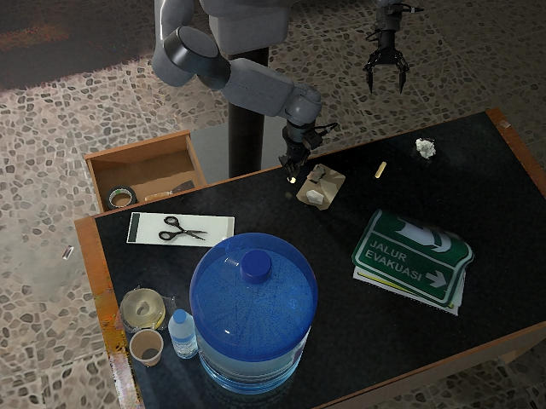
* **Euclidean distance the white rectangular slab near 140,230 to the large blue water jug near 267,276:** 0.67 m
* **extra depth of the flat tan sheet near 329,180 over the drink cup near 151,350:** 0.40 m
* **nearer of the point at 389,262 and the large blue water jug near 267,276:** The large blue water jug near 267,276
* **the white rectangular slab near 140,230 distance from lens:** 1.64 m
